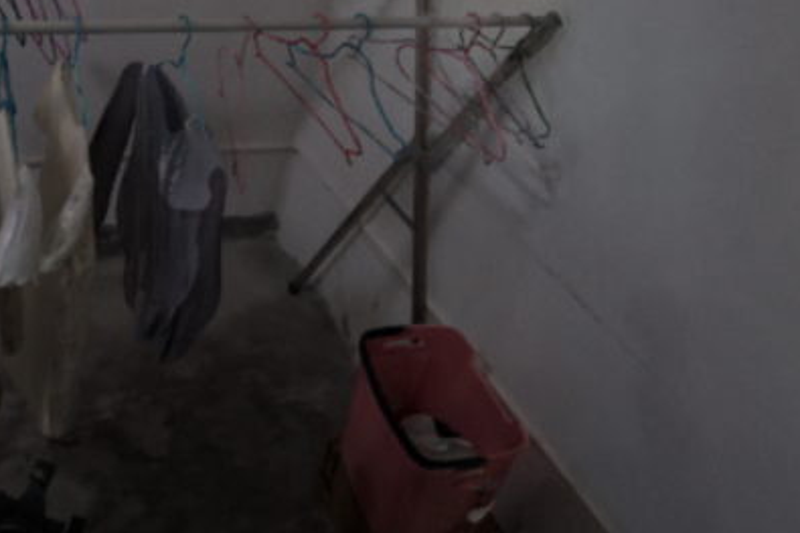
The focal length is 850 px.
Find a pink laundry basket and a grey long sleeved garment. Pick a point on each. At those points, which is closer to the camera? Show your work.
Pink laundry basket: pixel (426, 489), depth ~ 177.0 cm
Grey long sleeved garment: pixel (181, 173), depth ~ 138.0 cm
Comparison: 138.0 < 177.0
Answer: grey long sleeved garment
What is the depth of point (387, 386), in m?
2.132
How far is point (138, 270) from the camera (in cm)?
170.5
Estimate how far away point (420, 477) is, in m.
1.753
